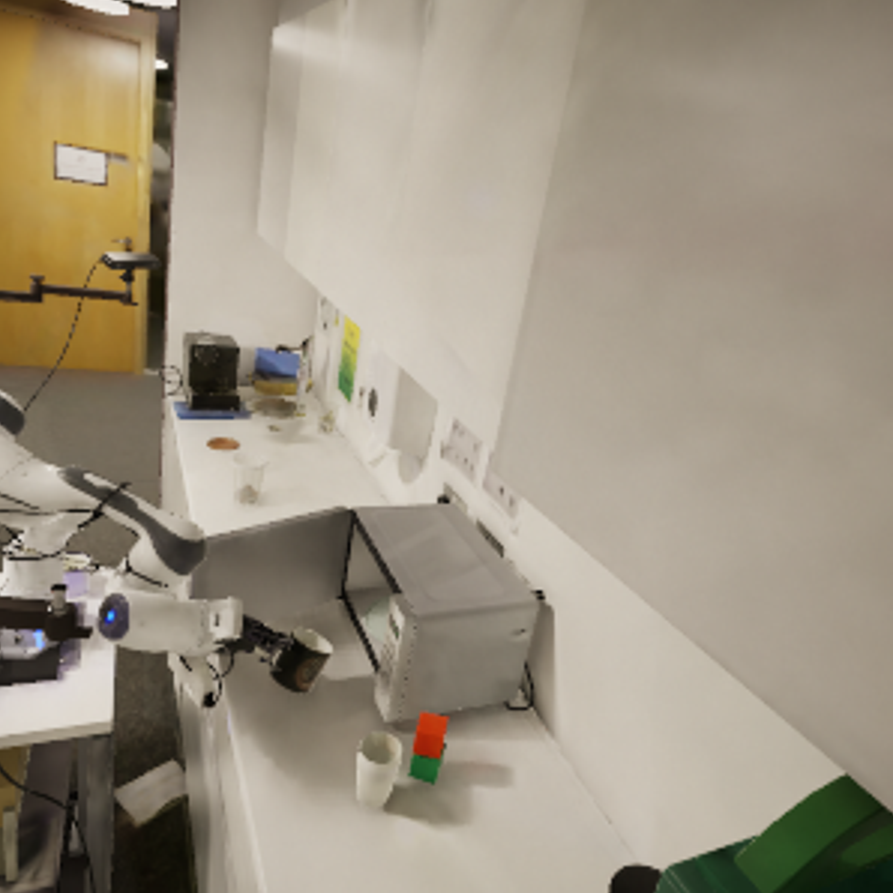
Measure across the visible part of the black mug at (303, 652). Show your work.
Actual size ≈ 12.2 cm
Opposite edges: (284, 686), (315, 632)
Apparent size = √((315 − 284)² + (686 − 632)²) = 62 px
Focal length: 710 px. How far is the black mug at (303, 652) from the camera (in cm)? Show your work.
Depth = focal length × actual size / apparent size = 710 × 12.2 / 62 = 139.7 cm
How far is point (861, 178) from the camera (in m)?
0.516
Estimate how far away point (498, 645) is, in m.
1.388
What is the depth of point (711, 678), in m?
1.041
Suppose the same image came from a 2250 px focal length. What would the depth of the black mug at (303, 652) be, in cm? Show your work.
Depth = focal length × actual size / apparent size = 2250 × 12.2 / 62 = 442.7 cm
